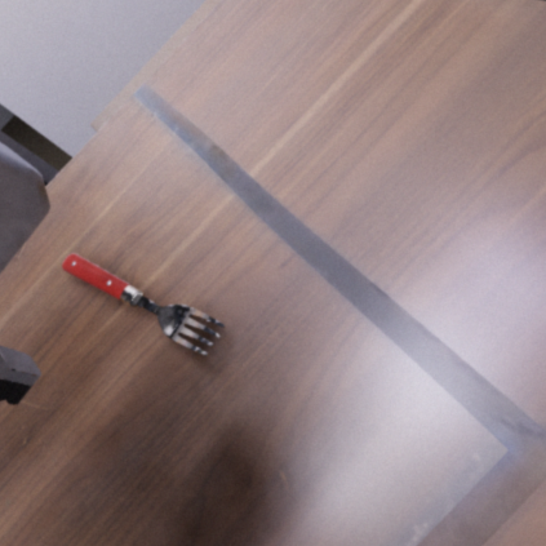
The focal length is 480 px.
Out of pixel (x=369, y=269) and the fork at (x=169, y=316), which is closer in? Pixel (x=369, y=269).
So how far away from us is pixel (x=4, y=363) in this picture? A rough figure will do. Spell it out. Eighteen centimetres.
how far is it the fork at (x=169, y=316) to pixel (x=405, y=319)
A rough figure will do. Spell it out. Sixteen centimetres.
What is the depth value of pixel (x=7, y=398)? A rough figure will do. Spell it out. Nineteen centimetres.
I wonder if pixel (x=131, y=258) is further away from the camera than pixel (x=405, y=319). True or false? True.
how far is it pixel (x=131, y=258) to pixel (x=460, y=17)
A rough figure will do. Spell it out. Thirty centimetres.
